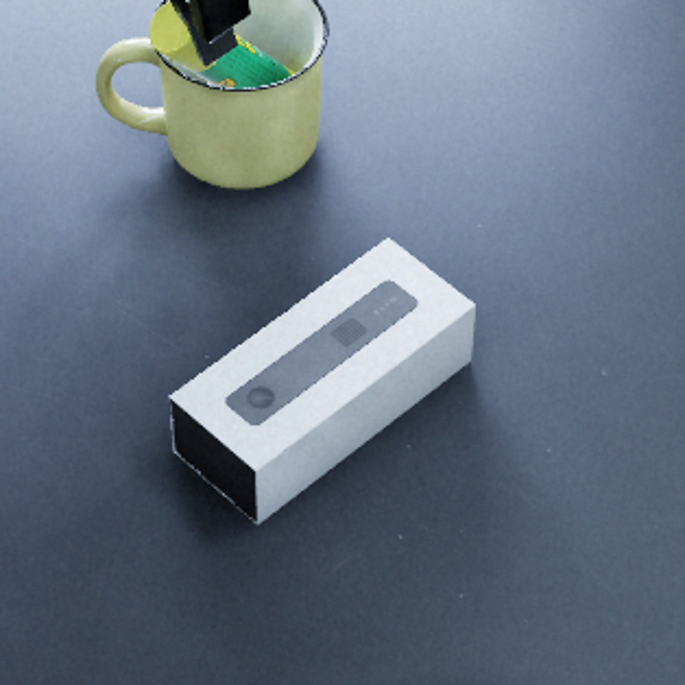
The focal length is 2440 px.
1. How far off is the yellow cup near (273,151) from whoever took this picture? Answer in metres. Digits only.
1.33
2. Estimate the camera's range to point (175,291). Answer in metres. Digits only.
1.31
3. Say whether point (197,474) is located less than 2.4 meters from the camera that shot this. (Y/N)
Y
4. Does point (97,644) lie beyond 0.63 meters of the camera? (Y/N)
Y
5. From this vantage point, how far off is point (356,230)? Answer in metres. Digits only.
1.34
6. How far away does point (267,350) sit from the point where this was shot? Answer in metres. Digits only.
1.23
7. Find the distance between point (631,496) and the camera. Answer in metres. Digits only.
1.23
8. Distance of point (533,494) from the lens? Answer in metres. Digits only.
1.23
